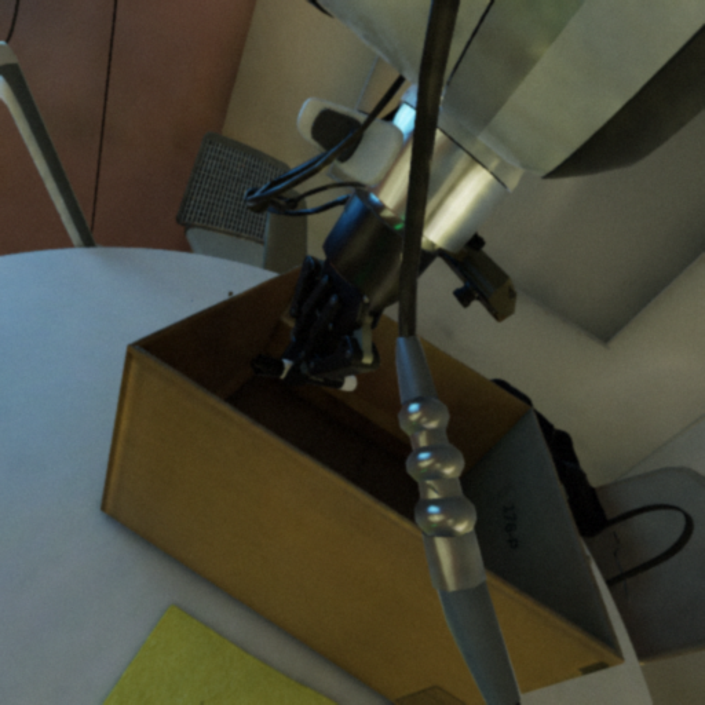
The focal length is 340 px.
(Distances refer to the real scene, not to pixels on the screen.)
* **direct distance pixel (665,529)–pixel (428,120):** 122.9 cm
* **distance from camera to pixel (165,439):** 30.2 cm
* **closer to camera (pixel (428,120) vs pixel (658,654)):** pixel (428,120)
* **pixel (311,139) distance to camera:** 20.5 cm
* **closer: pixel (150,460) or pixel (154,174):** pixel (150,460)
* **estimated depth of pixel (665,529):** 87.1 cm
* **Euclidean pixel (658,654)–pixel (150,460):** 105.8 cm
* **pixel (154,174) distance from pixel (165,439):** 196.2 cm
